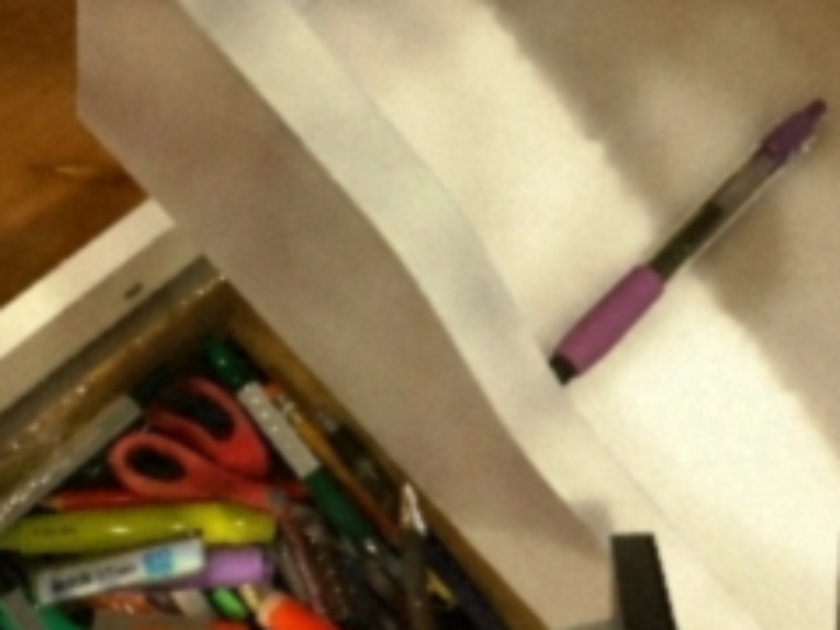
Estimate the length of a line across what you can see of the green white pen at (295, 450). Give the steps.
Actual size ≈ 12.5 cm
Opposite edges: (202, 336), (388, 563)
Size in pixels = sqrt((388 - 202)^2 + (563 - 336)^2) = 293 px
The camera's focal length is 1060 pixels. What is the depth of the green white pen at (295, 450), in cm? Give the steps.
Distance = focal length * actual size / size in pixels = 1060 * 12.5 / 293 = 45.2 cm
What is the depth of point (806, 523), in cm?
32.3
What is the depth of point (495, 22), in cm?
29.8
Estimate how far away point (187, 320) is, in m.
0.41
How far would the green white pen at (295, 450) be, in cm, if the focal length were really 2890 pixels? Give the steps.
Distance = focal length * actual size / size in pixels = 2890 * 12.5 / 293 = 123.3 cm
